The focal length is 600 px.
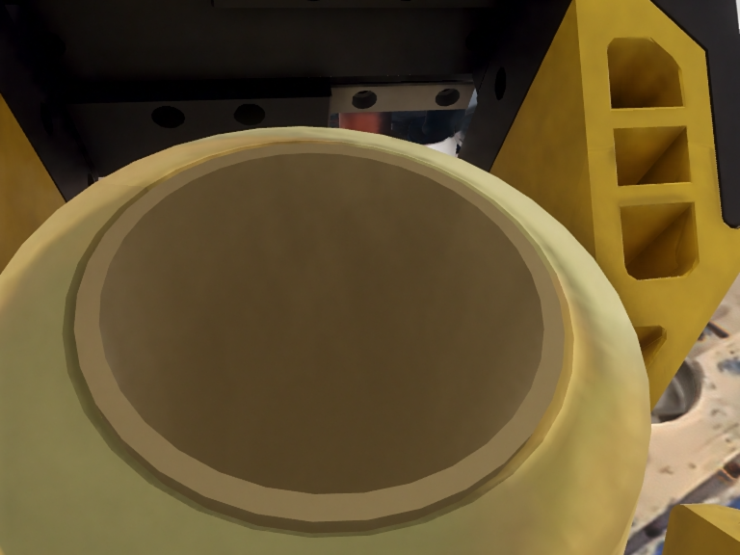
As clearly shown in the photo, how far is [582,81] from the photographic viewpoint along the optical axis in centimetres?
8.1

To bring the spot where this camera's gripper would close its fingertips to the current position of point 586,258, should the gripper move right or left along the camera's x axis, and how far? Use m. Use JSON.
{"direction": "right", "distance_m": 0.026}

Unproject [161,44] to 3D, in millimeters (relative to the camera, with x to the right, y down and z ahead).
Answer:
(-38, -42, 108)

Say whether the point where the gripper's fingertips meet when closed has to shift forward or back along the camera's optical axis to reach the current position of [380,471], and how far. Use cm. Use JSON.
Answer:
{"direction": "forward", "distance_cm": 3.0}

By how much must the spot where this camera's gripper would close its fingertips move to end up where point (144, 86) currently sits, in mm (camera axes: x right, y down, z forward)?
(-44, -79, 25)

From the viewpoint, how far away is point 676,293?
80 mm

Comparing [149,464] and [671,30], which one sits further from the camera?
[671,30]

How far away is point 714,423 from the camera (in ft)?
1.254

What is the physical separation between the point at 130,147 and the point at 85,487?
97 millimetres

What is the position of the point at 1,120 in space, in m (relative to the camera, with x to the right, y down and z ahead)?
(-0.051, -0.022, 0.082)

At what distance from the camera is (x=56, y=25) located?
0.102 metres

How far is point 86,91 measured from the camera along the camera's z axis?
4.51 inches

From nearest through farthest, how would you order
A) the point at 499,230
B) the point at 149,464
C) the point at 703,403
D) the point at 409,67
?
1. the point at 149,464
2. the point at 499,230
3. the point at 409,67
4. the point at 703,403

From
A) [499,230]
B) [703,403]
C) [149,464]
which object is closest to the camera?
[149,464]

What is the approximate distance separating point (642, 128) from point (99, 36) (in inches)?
3.57

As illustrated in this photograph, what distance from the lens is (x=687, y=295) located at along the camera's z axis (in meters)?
0.080

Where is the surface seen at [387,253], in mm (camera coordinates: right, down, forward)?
(2, -3, 82)

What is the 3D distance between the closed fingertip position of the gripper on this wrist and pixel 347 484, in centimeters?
4.3

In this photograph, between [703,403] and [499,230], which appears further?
[703,403]

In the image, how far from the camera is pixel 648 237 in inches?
3.51

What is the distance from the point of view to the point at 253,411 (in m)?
0.109

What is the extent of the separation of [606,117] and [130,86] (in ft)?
0.288

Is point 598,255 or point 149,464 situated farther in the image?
point 598,255

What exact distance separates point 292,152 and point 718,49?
63 mm

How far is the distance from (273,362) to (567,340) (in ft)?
0.186

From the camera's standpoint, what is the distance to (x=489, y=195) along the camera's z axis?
0.233 feet

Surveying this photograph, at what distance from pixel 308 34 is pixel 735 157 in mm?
74
